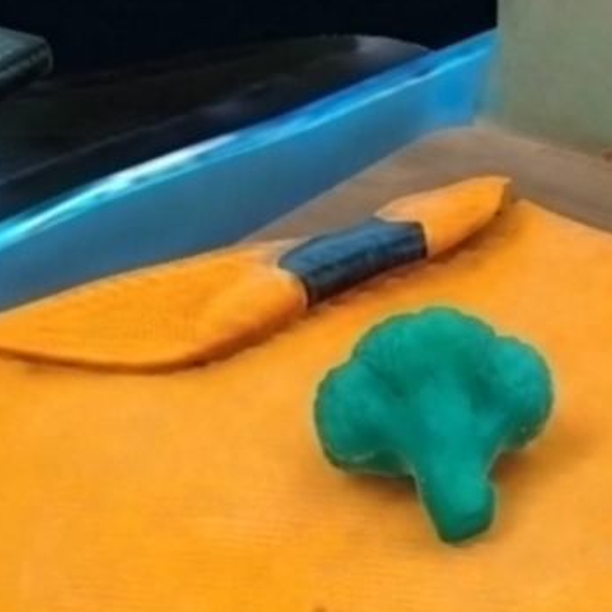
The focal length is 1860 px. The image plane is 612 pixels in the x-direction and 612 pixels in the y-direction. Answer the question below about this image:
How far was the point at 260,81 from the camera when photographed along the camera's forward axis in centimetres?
126.1

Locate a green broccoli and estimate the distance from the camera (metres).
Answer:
[454,372], 0.409 metres

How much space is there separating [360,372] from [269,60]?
899 mm

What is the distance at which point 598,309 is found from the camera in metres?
0.489

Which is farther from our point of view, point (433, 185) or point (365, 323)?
point (433, 185)

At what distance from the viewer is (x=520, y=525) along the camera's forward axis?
0.412 m

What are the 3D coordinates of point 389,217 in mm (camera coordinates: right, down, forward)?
(24, -25, 532)

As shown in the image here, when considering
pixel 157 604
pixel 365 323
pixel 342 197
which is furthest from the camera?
pixel 342 197

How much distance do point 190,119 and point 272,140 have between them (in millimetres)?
621

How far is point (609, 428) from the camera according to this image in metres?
0.441

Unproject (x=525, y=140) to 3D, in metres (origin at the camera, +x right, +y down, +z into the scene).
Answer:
(0.070, -0.053, 0.589)

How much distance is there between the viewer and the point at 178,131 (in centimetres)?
120.2

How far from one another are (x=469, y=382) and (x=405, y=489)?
0.107 feet

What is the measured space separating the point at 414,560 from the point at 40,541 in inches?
3.44

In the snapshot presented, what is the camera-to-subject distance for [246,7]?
1.277m

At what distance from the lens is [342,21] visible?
5.196 feet

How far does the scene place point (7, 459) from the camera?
18.06 inches

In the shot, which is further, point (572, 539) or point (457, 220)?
point (457, 220)
